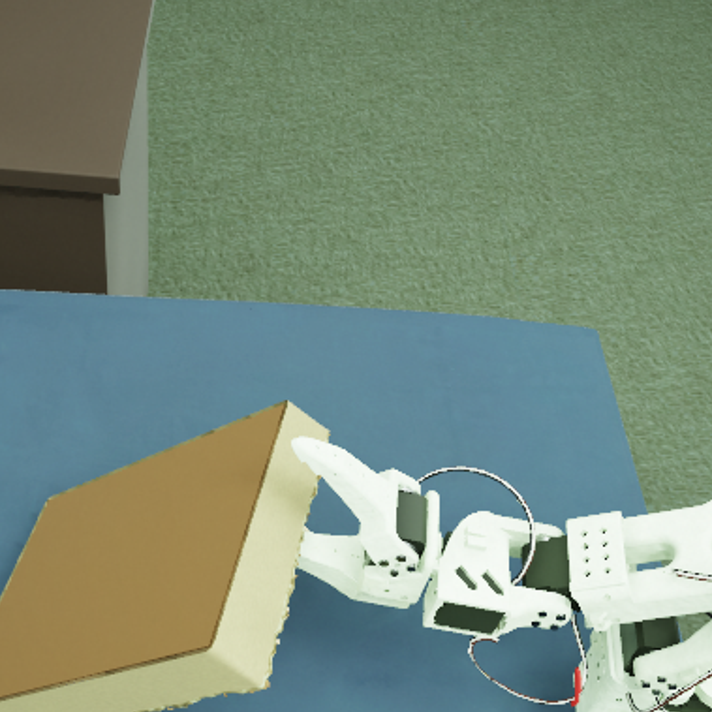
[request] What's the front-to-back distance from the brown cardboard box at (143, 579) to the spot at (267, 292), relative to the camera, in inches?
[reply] 57.0
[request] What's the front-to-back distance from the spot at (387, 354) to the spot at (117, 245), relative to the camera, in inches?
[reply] 16.1
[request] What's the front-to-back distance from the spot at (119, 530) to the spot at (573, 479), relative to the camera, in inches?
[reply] 8.5
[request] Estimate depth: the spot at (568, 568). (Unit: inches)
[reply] 21.5
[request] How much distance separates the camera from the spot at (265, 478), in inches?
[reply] 21.8
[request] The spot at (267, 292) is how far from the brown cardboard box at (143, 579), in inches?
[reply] 57.9
